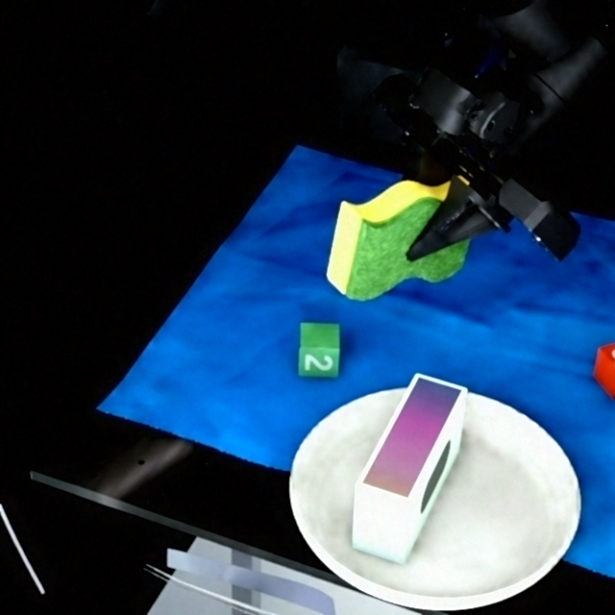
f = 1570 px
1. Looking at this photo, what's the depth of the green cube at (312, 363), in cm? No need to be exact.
119 cm
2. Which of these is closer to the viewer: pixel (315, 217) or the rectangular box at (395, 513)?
the rectangular box at (395, 513)
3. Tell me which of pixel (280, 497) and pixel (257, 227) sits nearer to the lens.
pixel (280, 497)
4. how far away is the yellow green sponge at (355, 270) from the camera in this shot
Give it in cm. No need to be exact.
108 cm
